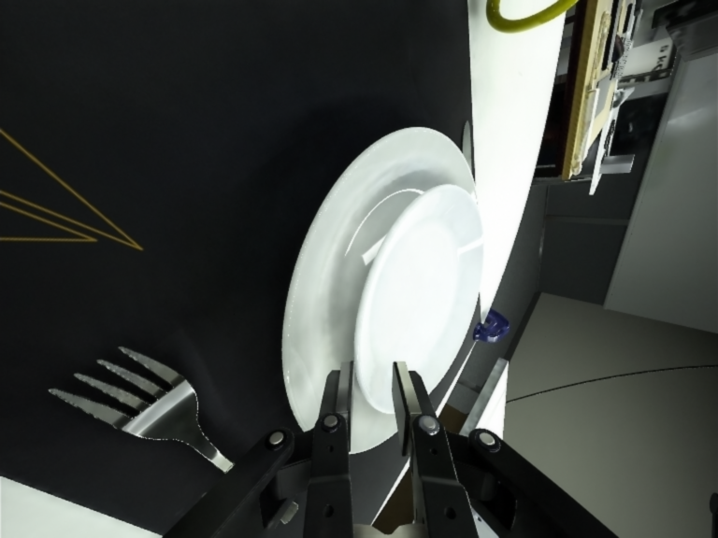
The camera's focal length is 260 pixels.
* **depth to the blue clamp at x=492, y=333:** 407 mm
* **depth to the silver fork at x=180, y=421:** 114 mm
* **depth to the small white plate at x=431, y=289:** 234 mm
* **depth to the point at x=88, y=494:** 99 mm
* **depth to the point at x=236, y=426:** 139 mm
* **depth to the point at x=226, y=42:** 103 mm
